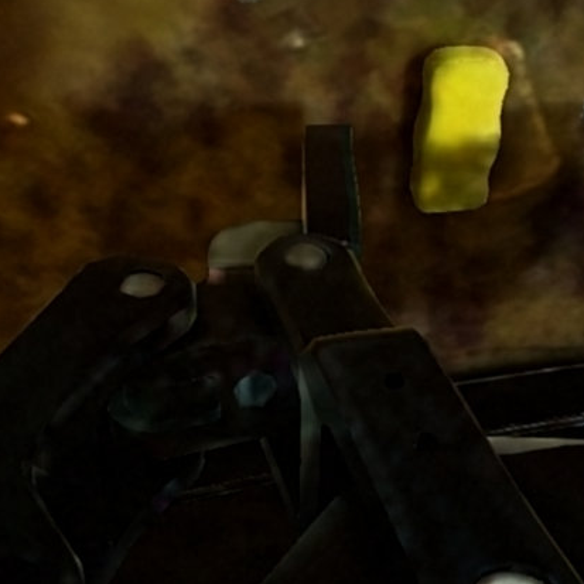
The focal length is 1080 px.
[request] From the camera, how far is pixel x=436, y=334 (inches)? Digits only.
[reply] 8.4
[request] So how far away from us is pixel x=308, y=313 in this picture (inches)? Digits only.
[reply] 4.5
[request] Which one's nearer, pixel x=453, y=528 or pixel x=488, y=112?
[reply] pixel x=453, y=528
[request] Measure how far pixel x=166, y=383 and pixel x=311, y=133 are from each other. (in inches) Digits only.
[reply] 2.1
